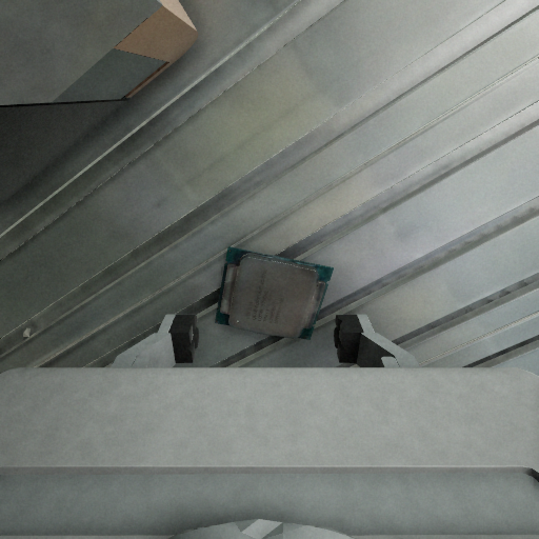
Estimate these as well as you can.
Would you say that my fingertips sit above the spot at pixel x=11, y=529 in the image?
Yes

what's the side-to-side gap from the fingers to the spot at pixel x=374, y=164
5 centimeters to the right

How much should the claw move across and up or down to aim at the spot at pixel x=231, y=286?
2 centimeters to the left and 2 centimeters up

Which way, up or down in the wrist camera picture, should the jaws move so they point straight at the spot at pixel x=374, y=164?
Up

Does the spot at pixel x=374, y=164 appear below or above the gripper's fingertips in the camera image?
Above

